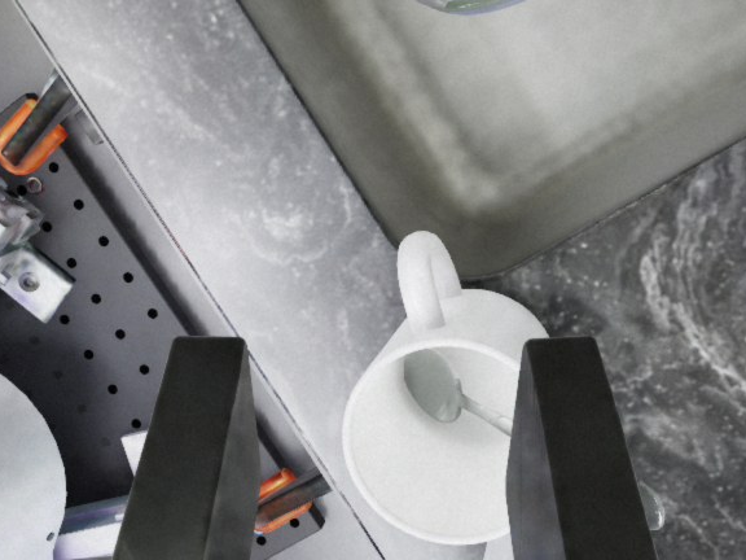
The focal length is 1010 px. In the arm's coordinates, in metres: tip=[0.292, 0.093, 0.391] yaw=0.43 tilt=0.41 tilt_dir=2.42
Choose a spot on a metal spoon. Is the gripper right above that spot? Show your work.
Metal spoon: at (434, 394)
Going straight down, the gripper lands at: (536, 103)
Gap right in the image ≈ -0.033 m
Gap up in the image ≈ -0.111 m
Image right, in the arm's axes = (cos(yaw), sin(yaw)) = (cos(0.43), sin(0.43)) = (0.909, 0.417)
Image up, in the arm's axes = (-sin(yaw), cos(yaw)) = (-0.417, 0.909)
Move = gap right * image right + gap up * image up = -0.033 * (0.909, 0.417) + (-0.111) * (-0.417, 0.909) = (0.016, -0.115) m
New position = tip + move = (0.292, 0.093) + (0.016, -0.115) = (0.308, -0.022) m
Distance to move = sqrt(0.016^2 + (-0.115)^2) = 0.116 m
Lined up (within 0.02 m)? 0.116 >= 0.02, so no
